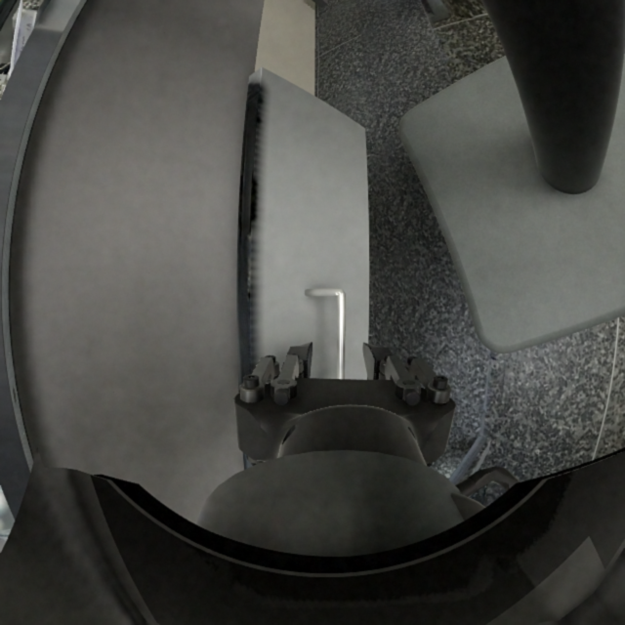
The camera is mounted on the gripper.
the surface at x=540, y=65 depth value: 0.15 meters.
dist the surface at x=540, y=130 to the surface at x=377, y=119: 0.79 meters.
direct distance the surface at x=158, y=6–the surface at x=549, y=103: 0.36 meters.
